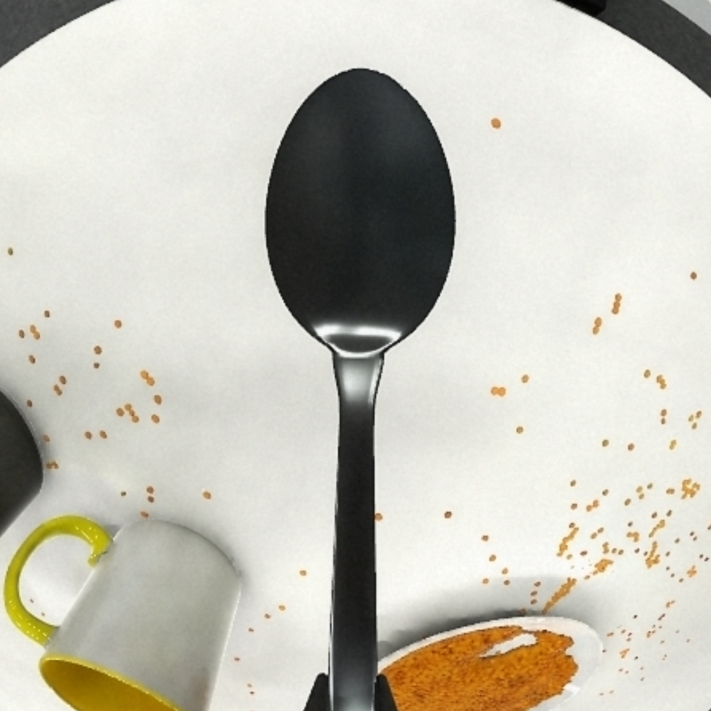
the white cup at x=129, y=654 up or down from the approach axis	down
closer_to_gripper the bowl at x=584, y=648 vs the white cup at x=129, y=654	the white cup
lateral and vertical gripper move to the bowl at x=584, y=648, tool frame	16.0 cm to the right and 13.0 cm down
